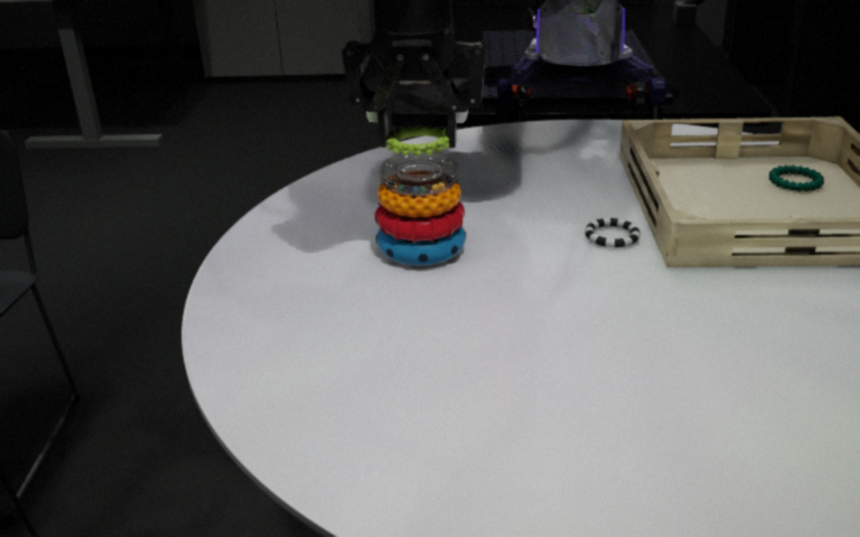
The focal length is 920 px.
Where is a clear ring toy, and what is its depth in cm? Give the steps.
Pixel: (449, 171)
Endpoints: (379, 175), (459, 173)
Apparent span = √((459 − 379)² + (175 − 173)²) = 80 px
True span ≈ 8.2 cm
Depth = focal length × true span ÷ apparent span = 920 × 8.2 ÷ 80 = 94.3 cm
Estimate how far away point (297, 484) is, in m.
0.687
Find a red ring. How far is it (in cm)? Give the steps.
Pixel: (389, 220)
Endpoints: (376, 222), (462, 221)
Apparent span = √((462 − 376)² + (222 − 221)²) = 86 px
True span ≈ 9.1 cm
Depth = focal length × true span ÷ apparent span = 920 × 9.1 ÷ 86 = 97.3 cm
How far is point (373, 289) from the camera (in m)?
0.935
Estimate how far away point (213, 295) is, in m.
0.930
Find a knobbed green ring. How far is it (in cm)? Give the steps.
Pixel: (407, 131)
Endpoints: (386, 143), (447, 137)
Apparent span = √((447 − 386)² + (143 − 137)²) = 61 px
True span ≈ 6.3 cm
Depth = focal length × true span ÷ apparent span = 920 × 6.3 ÷ 61 = 95.0 cm
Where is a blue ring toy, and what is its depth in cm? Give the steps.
Pixel: (436, 247)
Endpoints: (378, 246), (463, 245)
Apparent span = √((463 − 378)² + (246 − 245)²) = 85 px
True span ≈ 9.1 cm
Depth = focal length × true span ÷ apparent span = 920 × 9.1 ÷ 85 = 98.5 cm
